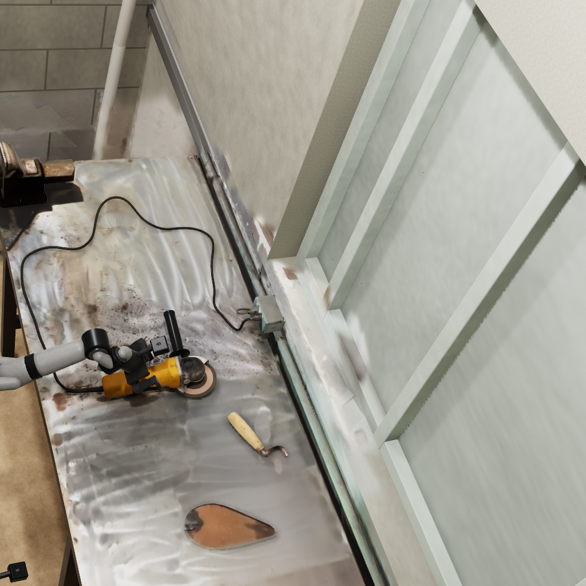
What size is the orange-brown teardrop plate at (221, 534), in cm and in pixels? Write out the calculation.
Actual size ≈ 22.7 cm
Opposite edges: (184, 526), (272, 526)
Size in the image = 272 - 184 = 88 px
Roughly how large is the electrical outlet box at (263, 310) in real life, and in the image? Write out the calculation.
Actual size ≈ 11.1 cm
Opposite edges: (258, 296), (272, 331)
Size in the image = √((272 - 258)² + (331 - 296)²) = 38 px
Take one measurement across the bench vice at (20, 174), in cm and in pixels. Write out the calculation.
Actual size ≈ 11.9 cm
Opposite edges: (3, 174), (44, 174)
Size in the image = 44 - 3 = 41 px
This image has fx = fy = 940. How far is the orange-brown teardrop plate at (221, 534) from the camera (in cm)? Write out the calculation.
Depth = focal length × actual size / size in the image = 940 × 22.7 / 88 = 242.5 cm
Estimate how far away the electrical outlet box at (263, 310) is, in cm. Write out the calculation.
Depth = focal length × actual size / size in the image = 940 × 11.1 / 38 = 274.6 cm
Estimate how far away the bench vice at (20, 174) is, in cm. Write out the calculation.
Depth = focal length × actual size / size in the image = 940 × 11.9 / 41 = 272.8 cm
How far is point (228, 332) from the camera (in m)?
2.739
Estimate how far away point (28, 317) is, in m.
2.596
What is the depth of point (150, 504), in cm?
235.8
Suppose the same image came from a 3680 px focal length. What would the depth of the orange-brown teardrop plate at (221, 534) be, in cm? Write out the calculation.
Depth = focal length × actual size / size in the image = 3680 × 22.7 / 88 = 949.3 cm
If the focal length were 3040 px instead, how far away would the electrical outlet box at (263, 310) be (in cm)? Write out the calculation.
Depth = focal length × actual size / size in the image = 3040 × 11.1 / 38 = 888.0 cm
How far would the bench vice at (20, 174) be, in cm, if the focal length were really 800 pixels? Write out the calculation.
Depth = focal length × actual size / size in the image = 800 × 11.9 / 41 = 232.2 cm
